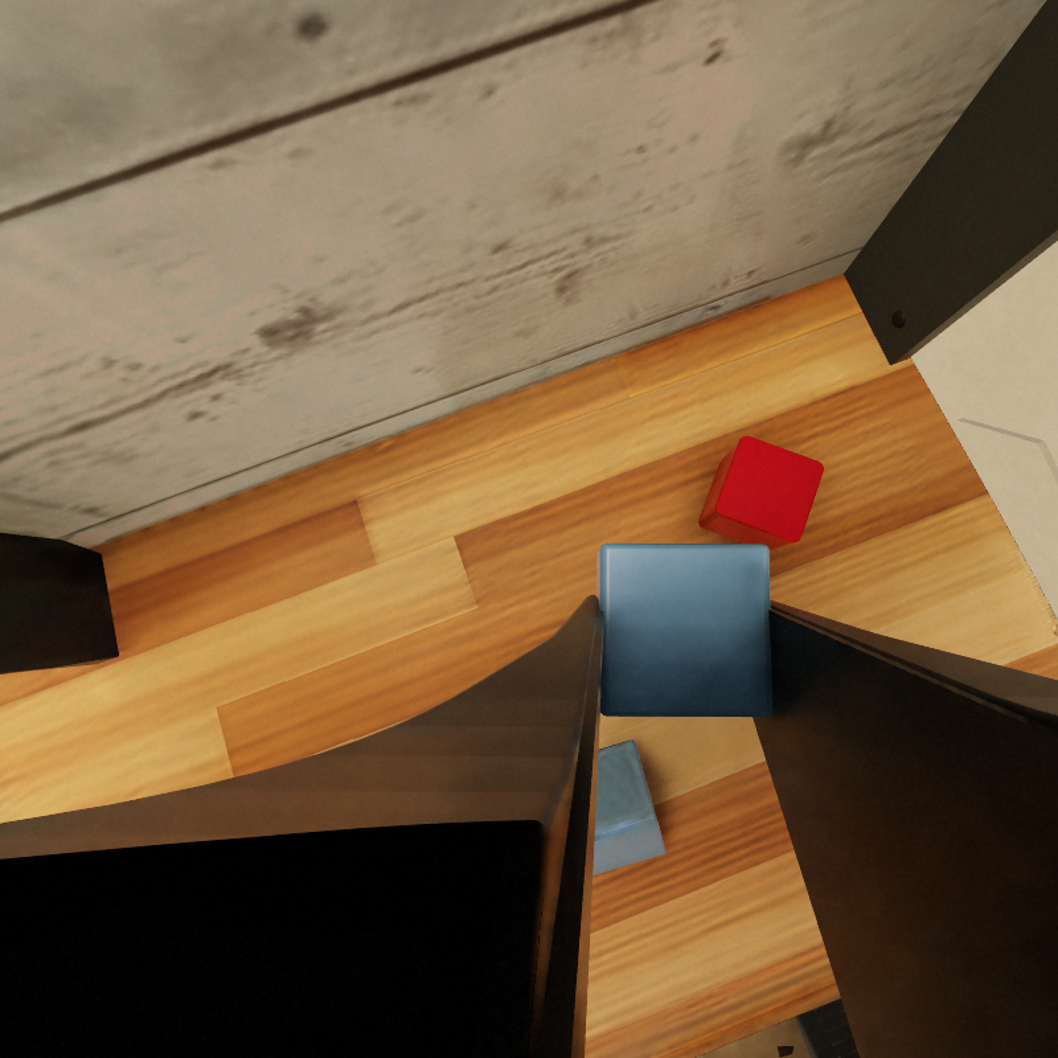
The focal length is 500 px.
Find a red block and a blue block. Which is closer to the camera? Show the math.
Red block: at (741, 489), depth ≈ 16.5 cm
Blue block: at (660, 616), depth ≈ 8.4 cm
Depths: 8.4 < 16.5
Closer to the camera: blue block
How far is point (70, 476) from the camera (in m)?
0.150
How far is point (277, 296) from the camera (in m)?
0.115
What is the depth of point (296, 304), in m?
0.120
